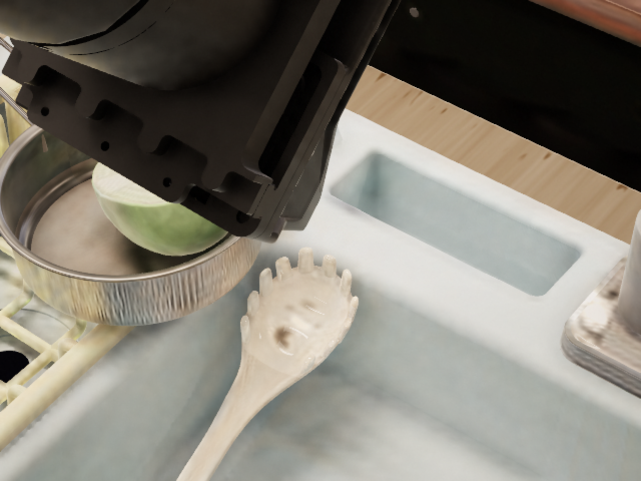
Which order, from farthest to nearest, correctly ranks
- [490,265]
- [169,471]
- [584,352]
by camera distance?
[490,265], [169,471], [584,352]

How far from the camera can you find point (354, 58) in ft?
1.330

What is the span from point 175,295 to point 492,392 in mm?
119

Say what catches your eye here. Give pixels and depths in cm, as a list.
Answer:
- spaghetti spoon (294, 341): 59.0 cm
- yellow dish rack (17, 418): 53.5 cm

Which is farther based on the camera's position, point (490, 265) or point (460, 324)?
point (490, 265)

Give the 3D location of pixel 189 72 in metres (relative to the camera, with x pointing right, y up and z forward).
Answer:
(-0.031, 0.039, 0.382)

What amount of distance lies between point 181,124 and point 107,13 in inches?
2.54

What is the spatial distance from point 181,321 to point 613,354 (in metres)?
0.150

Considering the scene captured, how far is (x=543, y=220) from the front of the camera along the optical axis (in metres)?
0.605

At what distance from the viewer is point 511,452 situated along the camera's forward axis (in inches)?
23.28

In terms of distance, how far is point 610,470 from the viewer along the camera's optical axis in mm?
563

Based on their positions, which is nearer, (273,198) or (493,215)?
(273,198)

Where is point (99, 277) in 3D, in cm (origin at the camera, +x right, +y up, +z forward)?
(-7.3, -1.2, 53.7)

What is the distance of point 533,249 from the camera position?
61.3 cm

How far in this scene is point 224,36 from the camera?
0.374 meters

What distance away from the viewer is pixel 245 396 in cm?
57.5

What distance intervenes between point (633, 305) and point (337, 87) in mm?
186

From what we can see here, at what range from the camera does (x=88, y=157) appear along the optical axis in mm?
616
